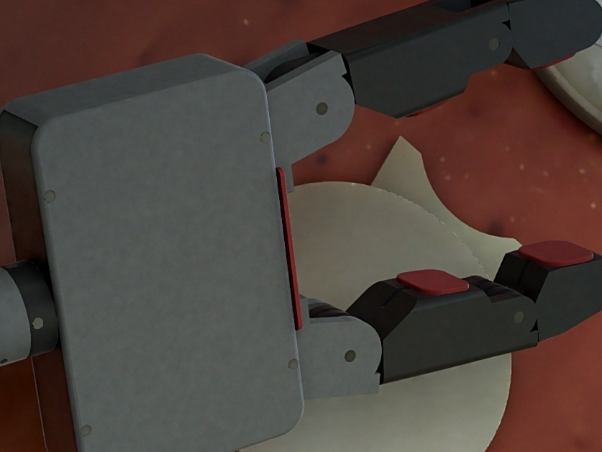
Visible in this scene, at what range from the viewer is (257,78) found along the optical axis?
3.514 ft

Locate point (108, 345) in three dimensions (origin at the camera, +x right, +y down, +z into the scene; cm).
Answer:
(-8.4, 5.3, 106.5)

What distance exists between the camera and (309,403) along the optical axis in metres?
1.21

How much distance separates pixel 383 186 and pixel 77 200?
271 millimetres

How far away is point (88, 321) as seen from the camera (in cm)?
105.7

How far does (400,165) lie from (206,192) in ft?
0.76

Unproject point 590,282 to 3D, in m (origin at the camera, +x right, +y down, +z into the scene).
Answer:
(0.143, 0.028, 1.195)

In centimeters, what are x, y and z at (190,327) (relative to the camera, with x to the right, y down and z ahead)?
(-4.9, 4.5, 108.4)

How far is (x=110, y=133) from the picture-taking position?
3.417ft

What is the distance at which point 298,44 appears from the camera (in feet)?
3.67

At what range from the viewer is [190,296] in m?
1.08

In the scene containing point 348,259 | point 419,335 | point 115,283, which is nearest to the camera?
point 115,283

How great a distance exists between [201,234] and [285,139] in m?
0.06

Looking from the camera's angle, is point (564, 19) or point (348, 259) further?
point (348, 259)

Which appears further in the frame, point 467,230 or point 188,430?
point 467,230

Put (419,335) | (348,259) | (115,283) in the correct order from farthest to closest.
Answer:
(348,259)
(419,335)
(115,283)

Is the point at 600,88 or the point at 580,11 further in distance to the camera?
the point at 600,88

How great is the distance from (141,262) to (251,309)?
0.06 metres

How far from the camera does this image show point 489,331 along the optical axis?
116.9 centimetres

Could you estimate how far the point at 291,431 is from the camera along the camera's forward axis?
1.21m

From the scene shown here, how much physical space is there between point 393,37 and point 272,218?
0.10 metres

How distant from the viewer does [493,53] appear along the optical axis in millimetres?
1133

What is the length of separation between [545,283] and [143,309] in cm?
22.0
